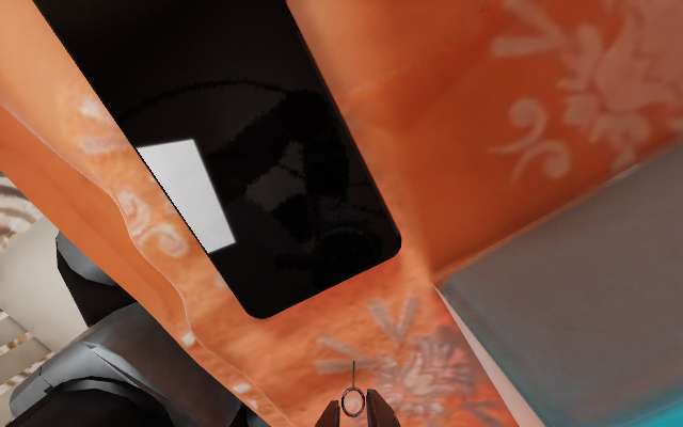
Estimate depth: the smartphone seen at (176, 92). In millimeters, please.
76 mm

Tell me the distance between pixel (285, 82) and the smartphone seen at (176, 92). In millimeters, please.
37 mm

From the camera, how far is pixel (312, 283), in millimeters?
91 mm

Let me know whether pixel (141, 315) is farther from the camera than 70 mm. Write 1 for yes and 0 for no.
1

